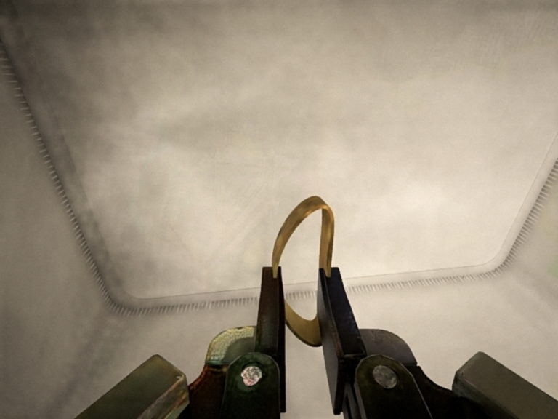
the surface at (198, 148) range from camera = 0.17 m
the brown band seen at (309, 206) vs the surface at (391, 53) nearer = the brown band seen at (309, 206)
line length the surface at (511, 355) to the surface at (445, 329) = 0.04 m
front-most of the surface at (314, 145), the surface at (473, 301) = the surface at (314, 145)
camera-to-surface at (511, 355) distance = 0.20 m
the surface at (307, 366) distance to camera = 0.19 m
